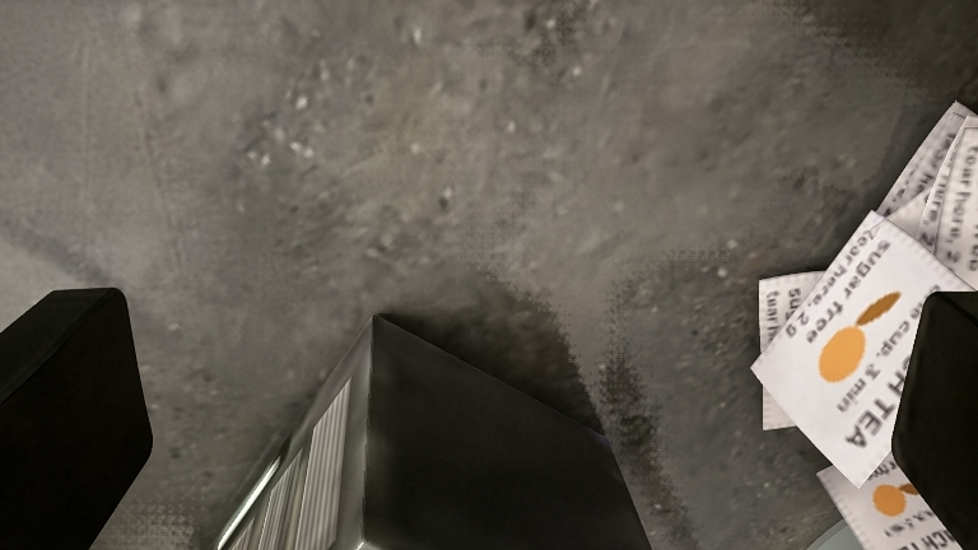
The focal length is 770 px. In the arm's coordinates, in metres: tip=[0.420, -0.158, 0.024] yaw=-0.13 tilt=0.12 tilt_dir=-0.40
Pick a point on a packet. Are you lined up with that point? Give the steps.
Packet: at (886, 204)
Where the gripper would land: (453, 112)
Error right in the image ≈ 0.122 m
Error up in the image ≈ -0.028 m
Image right, in the arm's axes = (cos(yaw), sin(yaw)) = (cos(-0.13), sin(-0.13)) = (0.992, -0.130)
Image up, in the arm's axes = (-sin(yaw), cos(yaw)) = (0.130, 0.992)
Move = error right × image right + error up × image up = 0.122 × (0.992, -0.130) + (-0.028) × (0.130, 0.992) = (0.117, -0.044) m
New position = tip + move = (0.420, -0.158) + (0.117, -0.044) = (0.537, -0.202) m
Length of the move = √(0.117² + (-0.044)²) = 0.125 m
Lined up (within 0.02 m)? 0.125 ≥ 0.02, so no
